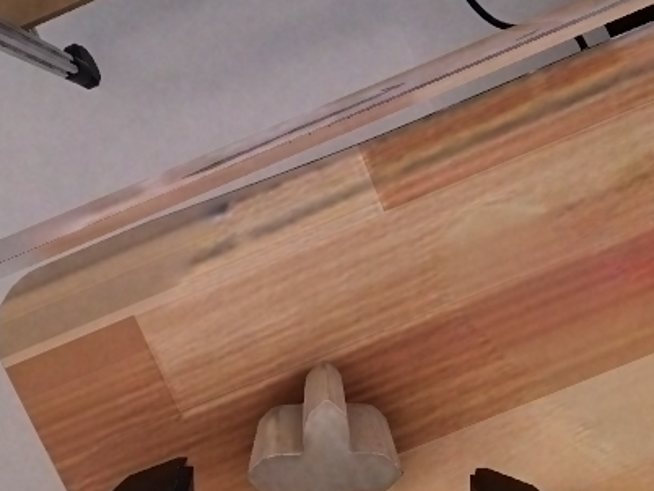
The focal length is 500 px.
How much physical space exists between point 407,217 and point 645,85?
66 millimetres

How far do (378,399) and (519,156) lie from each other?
71mm

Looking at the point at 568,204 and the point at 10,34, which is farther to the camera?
the point at 10,34

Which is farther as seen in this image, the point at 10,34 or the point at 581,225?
the point at 10,34

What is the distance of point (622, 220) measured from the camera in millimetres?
127

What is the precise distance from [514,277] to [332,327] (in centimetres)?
4.8

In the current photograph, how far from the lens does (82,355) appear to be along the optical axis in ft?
0.416

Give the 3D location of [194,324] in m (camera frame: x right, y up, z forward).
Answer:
(-0.034, -0.020, 0.127)

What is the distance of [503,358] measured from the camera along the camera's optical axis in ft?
0.428

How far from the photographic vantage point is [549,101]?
0.123m

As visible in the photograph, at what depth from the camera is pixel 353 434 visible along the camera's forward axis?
114 millimetres

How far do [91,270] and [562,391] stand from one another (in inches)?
4.94

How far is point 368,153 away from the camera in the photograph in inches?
4.84

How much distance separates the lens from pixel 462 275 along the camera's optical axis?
127mm

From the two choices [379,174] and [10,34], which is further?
[10,34]

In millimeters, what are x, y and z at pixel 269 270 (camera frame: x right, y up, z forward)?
(-15, -6, 126)

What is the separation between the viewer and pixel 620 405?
0.436ft
